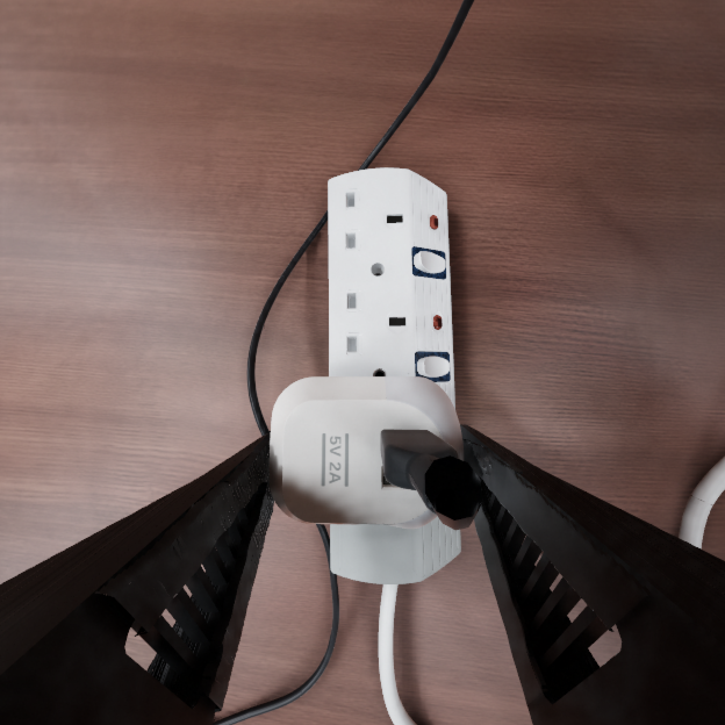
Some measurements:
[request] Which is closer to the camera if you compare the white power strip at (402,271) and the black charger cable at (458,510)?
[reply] the black charger cable
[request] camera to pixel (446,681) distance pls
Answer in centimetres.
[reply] 13 centimetres
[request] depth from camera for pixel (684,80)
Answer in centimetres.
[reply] 14 centimetres
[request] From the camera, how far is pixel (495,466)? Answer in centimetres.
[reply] 7 centimetres
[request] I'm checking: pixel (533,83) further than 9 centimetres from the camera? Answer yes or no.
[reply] yes
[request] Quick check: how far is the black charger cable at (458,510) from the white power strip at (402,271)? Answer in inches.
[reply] 4 inches
